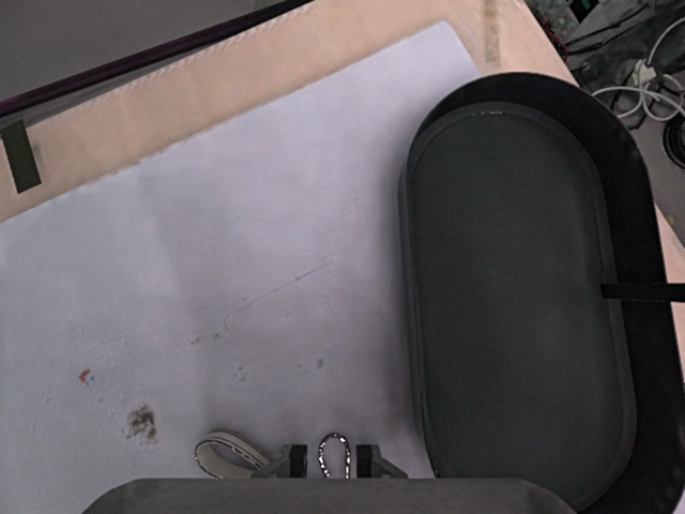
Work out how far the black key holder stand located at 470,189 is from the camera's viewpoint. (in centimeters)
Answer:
20.7 centimeters, roughly.
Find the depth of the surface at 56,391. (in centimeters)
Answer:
Around 19.5 centimeters.
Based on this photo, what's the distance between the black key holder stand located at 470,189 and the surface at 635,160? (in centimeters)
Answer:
Around 10.0 centimeters, point to point.
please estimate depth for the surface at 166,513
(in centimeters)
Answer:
11.2 centimeters, roughly.
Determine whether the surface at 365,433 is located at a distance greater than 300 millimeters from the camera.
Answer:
No.
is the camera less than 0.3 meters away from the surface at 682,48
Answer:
No.
